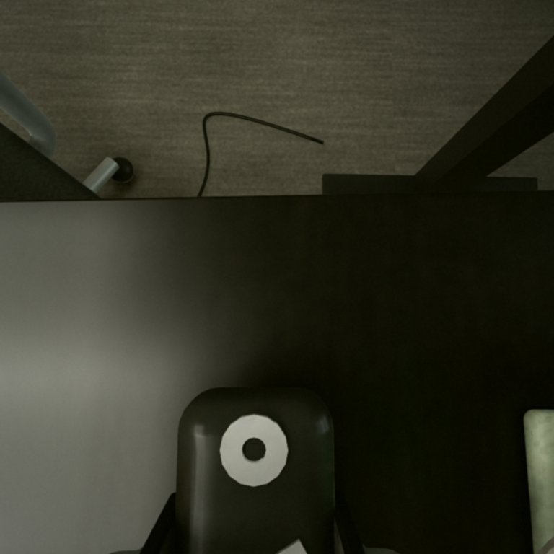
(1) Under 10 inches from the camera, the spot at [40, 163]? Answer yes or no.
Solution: No
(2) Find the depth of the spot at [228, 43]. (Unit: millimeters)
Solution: 993
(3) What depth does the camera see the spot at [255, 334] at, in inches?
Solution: 6.5
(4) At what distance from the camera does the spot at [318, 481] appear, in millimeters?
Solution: 112
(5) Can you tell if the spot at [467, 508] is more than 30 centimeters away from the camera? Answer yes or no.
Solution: No
